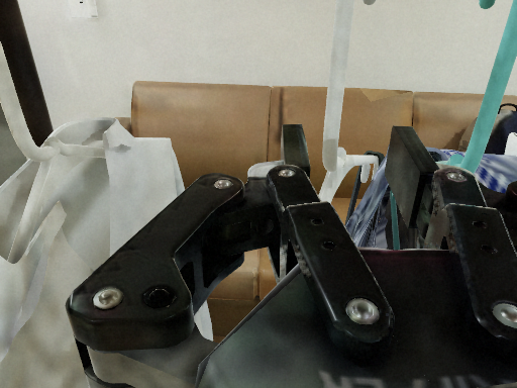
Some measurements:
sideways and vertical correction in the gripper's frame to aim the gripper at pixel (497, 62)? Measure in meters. right by 0.055 m, then up by 0.031 m
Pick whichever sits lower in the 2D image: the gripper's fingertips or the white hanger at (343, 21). the gripper's fingertips
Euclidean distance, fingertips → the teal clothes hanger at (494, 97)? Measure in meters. about 0.061 m
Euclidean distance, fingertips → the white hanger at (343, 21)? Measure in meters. about 0.046 m
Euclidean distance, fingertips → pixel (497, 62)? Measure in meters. about 0.064 m
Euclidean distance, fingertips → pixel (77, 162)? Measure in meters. about 0.154 m
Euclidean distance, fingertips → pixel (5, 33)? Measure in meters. about 0.249 m
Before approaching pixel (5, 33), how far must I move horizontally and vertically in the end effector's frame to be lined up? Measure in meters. left by 0.203 m, then up by 0.013 m
